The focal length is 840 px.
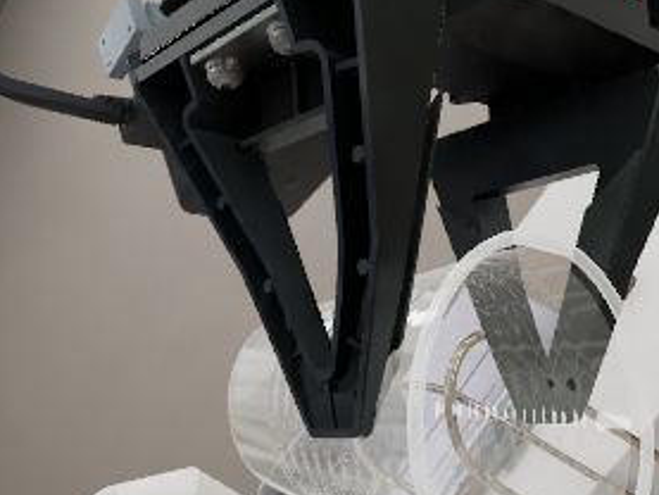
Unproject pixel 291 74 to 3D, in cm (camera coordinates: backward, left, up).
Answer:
(-16.4, 0.8, 3.3)

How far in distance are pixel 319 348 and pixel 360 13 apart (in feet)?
0.198

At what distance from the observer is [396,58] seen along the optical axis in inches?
5.26

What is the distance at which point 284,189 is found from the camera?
25.1cm

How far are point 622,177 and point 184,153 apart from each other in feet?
0.303

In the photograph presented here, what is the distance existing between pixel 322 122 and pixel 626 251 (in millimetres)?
76

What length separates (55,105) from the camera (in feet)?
0.680

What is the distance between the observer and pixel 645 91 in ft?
0.612

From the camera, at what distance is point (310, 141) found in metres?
0.236

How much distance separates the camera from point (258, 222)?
0.533 feet

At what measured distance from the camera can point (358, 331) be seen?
14.9 centimetres

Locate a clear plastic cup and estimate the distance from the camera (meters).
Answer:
(534, 493), 0.185 meters

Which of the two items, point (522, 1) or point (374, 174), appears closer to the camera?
point (374, 174)

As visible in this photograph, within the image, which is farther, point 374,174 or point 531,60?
point 531,60

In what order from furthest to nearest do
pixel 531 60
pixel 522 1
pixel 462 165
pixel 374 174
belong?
pixel 462 165 > pixel 531 60 > pixel 522 1 > pixel 374 174

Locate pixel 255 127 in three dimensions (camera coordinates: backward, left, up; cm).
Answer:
(-17.3, 1.5, 2.5)

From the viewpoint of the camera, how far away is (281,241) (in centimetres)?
16.4

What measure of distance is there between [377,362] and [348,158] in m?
0.035
